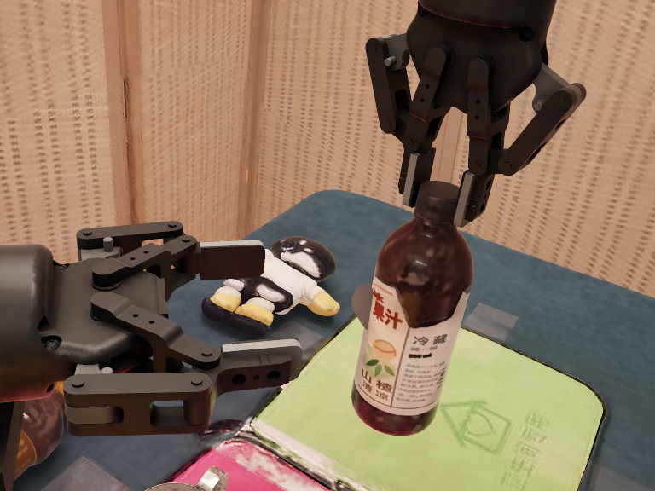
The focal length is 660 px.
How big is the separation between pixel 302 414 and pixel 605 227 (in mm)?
804

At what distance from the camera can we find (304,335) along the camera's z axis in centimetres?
75.7

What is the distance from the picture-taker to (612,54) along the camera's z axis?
3.615 feet

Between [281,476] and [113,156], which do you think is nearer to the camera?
[281,476]

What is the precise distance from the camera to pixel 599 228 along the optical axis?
1218mm

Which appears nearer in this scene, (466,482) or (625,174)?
(466,482)

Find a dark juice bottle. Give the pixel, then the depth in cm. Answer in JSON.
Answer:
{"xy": [421, 332], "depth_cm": 44.0}

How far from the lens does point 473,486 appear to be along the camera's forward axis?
59.3 centimetres

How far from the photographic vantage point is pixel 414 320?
0.44m

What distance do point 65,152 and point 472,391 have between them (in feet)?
2.50

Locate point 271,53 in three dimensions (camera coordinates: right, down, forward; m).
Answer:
(-0.130, -0.446, 1.523)

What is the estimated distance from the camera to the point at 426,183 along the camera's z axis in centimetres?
42.8

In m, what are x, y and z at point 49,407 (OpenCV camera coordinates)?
(-0.231, 0.135, 0.548)

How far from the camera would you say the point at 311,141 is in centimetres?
155.4

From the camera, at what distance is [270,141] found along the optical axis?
1.62 m

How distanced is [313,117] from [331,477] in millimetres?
1071

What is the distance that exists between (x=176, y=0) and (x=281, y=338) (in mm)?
1036

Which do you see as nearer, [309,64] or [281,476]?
[281,476]
